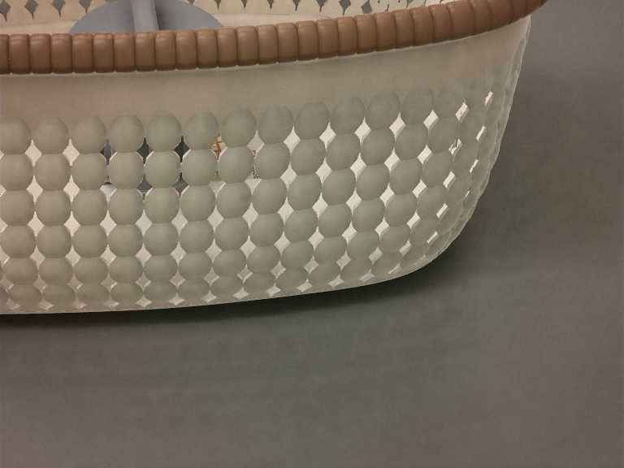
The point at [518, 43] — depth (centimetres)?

55.2 centimetres

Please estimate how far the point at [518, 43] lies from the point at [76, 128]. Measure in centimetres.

15.9 centimetres

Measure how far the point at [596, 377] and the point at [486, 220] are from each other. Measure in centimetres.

9.3 centimetres

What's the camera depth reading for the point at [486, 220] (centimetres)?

65.4 centimetres

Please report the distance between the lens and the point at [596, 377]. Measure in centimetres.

59.3 centimetres

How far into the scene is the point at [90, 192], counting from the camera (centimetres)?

53.2 centimetres

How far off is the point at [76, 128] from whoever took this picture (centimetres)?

51.0 centimetres

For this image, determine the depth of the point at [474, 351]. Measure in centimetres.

60.0 centimetres

